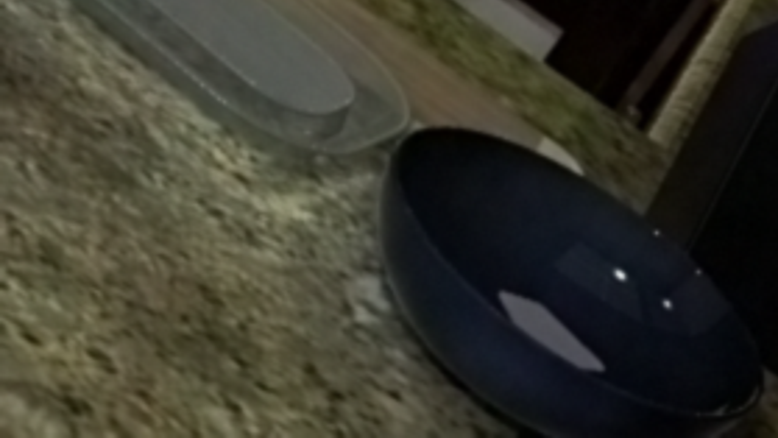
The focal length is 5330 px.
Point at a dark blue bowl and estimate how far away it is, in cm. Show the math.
Pixel: (667, 355)
Edge pixels: (383, 172), (725, 429)
Span in pixels = sqrt((725 - 383)^2 + (429 - 172)^2) = 428 px
Physical span ≈ 18.0 cm
Distance from the camera = focal length * physical span / span in pixels = 5330 * 18.0 / 428 = 224.2 cm
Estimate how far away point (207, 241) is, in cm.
221.4
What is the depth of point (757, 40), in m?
2.646
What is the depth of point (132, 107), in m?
2.279
